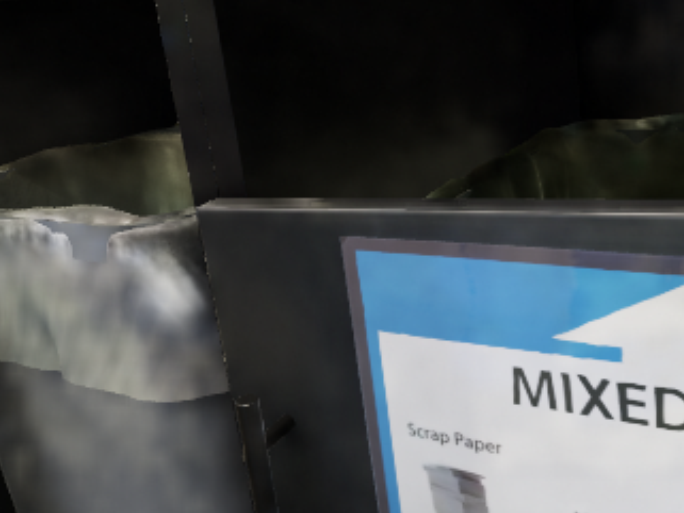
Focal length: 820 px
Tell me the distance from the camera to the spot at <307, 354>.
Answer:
42 cm.
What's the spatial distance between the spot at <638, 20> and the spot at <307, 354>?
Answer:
61 cm.
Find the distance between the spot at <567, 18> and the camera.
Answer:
87 cm.
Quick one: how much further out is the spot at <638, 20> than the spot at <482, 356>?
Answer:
49 cm.
